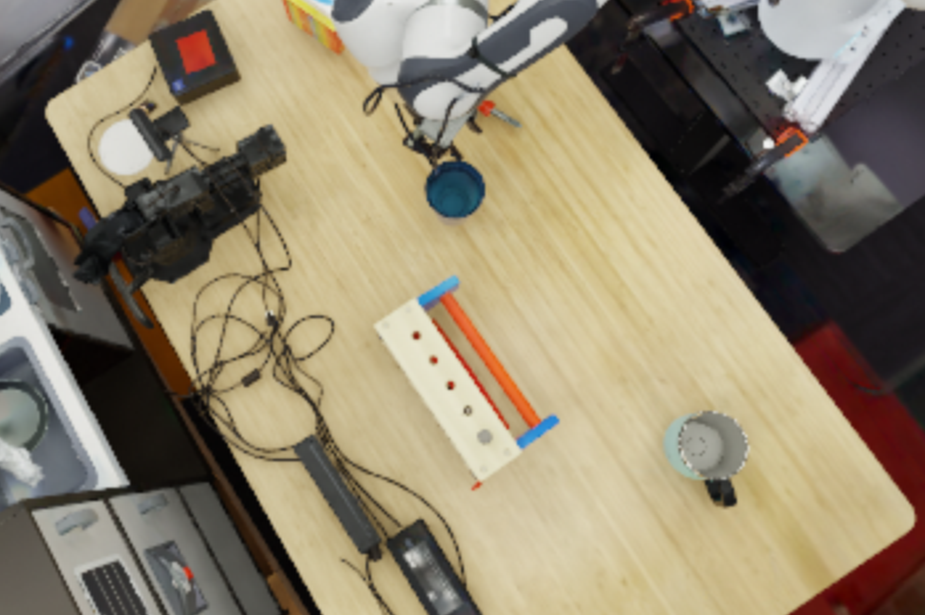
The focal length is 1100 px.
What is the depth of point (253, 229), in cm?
169.5
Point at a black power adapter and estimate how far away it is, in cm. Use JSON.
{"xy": [414, 555], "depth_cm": 152.3}
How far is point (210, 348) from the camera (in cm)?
165.2
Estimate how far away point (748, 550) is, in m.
1.506
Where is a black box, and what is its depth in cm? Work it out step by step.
Pixel: (181, 54)
Edge pixels: (178, 21), (209, 92)
Size in pixels = sqrt((209 - 178)**2 + (92 - 21)**2) = 77 px
True size ~ 12.4 cm
Depth = focal length * true size / size in pixels = 1100 * 12.4 / 77 = 177.1 cm
